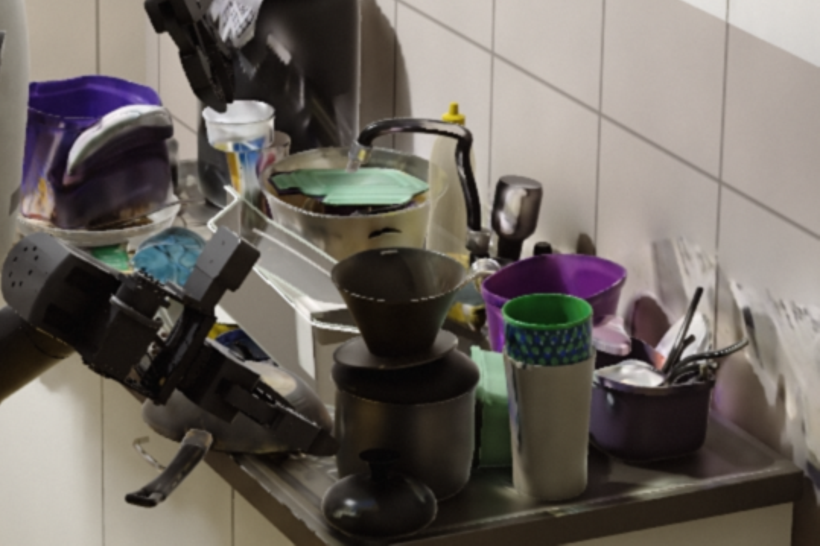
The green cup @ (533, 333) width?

0.1 m

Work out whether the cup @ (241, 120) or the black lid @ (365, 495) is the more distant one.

The cup

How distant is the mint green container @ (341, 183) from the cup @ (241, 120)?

0.2 m

